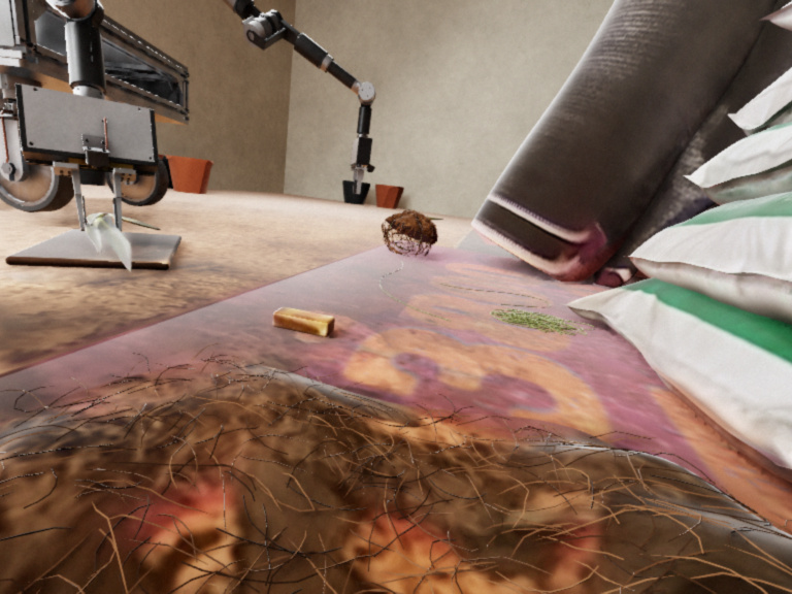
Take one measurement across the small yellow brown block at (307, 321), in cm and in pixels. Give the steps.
Physical size ≈ 5.5 cm
Opposite edges: (273, 315), (334, 327)
Size in pixels = √((334 - 273)² + (327 - 315)²) = 62 px
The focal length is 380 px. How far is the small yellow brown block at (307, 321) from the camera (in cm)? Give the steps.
Depth = focal length · physical size / size in pixels = 380 · 5.5 / 62 = 33.7 cm
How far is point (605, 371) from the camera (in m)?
0.328
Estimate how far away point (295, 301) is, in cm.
41.9
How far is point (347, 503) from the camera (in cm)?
15.4
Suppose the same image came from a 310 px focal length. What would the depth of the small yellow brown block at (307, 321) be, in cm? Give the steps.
Depth = focal length · physical size / size in pixels = 310 · 5.5 / 62 = 27.5 cm
